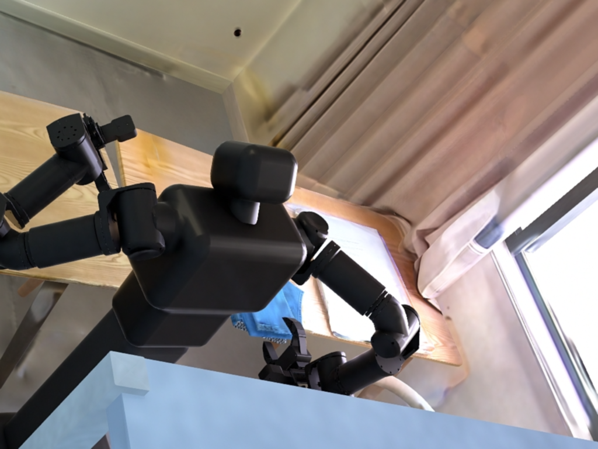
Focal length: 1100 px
Looking through the camera, the spot at pixel x=155, y=291 is about 2.27 m away.
The distance between the lens and the spot at pixel x=141, y=239 is 2.16 m.
Straight-line distance, the spot at pixel x=155, y=291 to the spot at pixel x=128, y=204: 0.20 m.
The real-world distance between the spot at pixel x=325, y=237 and the spot at pixel x=141, y=239 is approximately 0.50 m.
Comparing the spot at pixel x=416, y=345 with the spot at pixel x=211, y=218, the nearer to the camera is the spot at pixel x=211, y=218.
As the crow flies, the spot at pixel x=211, y=218 to the spot at pixel x=282, y=266 is 0.21 m.
The image puts the spot at pixel x=282, y=266 at a depth of 2.36 m.
From the viewpoint of this photo, the spot at pixel x=128, y=204 is 2.19 m away.
